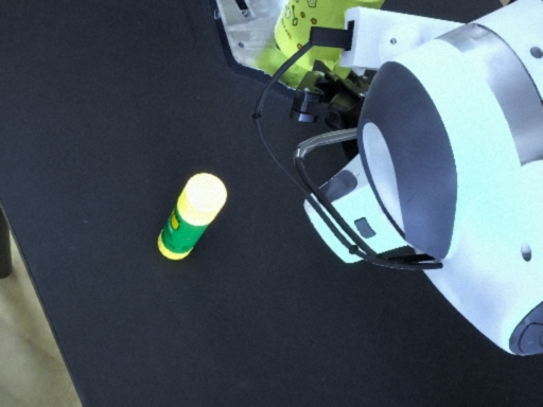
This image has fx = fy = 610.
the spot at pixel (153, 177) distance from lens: 0.556m.
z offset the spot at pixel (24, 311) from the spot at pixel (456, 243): 0.848m.
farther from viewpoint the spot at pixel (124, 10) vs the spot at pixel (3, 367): The spot at pixel (3, 367).
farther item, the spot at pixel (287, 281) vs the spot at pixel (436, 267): The spot at pixel (287, 281).
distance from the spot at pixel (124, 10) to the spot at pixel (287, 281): 0.318m.
